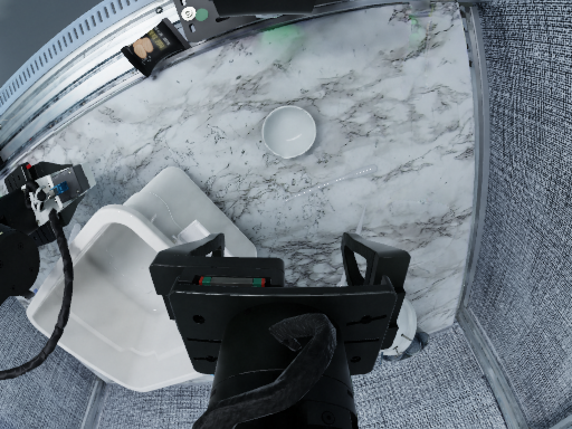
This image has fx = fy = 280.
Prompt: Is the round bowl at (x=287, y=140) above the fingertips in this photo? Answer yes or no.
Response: yes

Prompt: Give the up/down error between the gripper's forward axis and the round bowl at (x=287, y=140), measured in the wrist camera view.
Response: up 0.047 m

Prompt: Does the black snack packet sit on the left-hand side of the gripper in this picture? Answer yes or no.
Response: yes

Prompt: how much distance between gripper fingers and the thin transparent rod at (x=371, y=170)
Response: 0.205 m

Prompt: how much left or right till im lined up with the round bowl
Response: right 0.004 m

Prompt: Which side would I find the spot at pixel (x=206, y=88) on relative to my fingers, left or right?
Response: left

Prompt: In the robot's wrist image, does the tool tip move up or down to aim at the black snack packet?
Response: up

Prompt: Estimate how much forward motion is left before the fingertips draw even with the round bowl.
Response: 0.167 m

